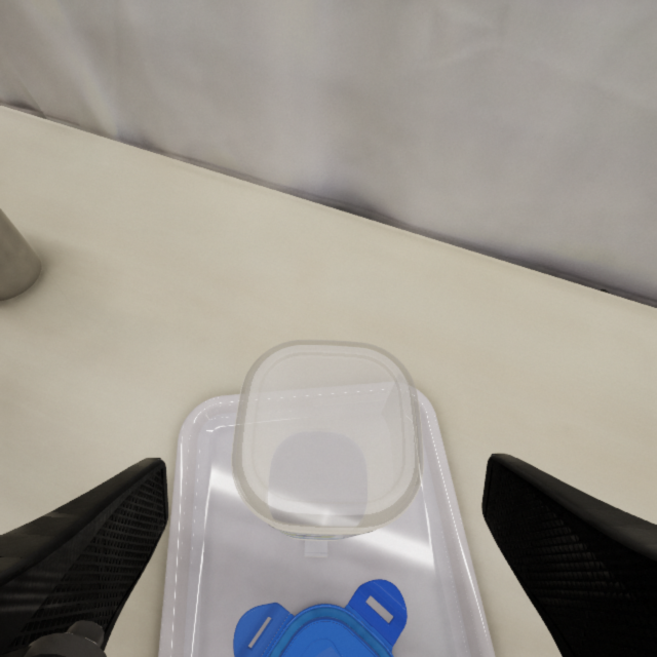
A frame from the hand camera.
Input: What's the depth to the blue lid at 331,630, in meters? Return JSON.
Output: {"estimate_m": 0.221}
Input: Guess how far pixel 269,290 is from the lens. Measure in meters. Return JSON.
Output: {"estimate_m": 0.346}
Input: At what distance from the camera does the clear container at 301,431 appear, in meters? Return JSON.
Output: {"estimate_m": 0.116}
